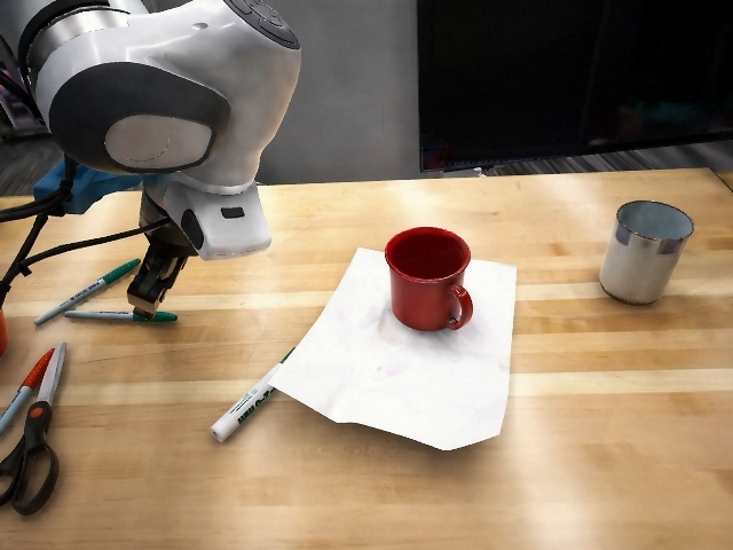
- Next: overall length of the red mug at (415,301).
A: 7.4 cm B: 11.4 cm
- B
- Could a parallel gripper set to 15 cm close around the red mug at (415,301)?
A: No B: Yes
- B
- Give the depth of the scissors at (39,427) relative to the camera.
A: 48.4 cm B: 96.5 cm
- A
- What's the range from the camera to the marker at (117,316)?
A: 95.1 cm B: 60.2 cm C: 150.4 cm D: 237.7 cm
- B
